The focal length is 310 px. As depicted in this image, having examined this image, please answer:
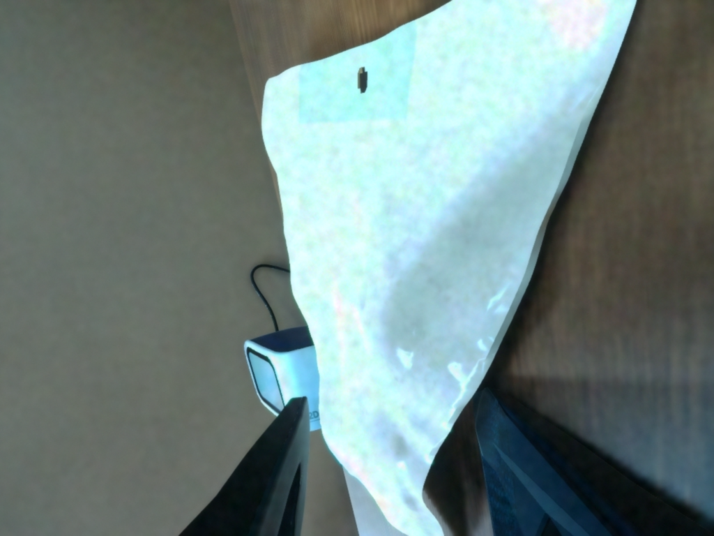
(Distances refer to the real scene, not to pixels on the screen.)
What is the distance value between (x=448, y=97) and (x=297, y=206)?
9.6cm

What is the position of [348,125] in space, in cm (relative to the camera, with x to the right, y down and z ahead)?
(-0.3, -5.3, 11.5)

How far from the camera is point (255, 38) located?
0.293 metres

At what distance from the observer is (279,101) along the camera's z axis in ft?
0.471

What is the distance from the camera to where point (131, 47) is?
36.7 centimetres

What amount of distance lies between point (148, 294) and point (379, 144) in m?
0.415

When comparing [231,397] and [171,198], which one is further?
[231,397]

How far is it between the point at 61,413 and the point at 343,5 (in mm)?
515

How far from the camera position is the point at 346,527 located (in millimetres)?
556

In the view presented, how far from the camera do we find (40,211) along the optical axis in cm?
34.7

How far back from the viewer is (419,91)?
74mm

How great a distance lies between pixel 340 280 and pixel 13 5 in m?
0.493

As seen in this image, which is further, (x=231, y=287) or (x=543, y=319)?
(x=231, y=287)

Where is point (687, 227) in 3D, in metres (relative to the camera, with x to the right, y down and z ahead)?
(0.045, -0.006, 0.041)

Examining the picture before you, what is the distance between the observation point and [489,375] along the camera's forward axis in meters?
0.090

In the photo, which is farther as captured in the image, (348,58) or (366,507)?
(366,507)

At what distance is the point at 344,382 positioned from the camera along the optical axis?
0.436 ft

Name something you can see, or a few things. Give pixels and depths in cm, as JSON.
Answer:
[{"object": "plastic bag package", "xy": [451, 223], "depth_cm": 7.0}]
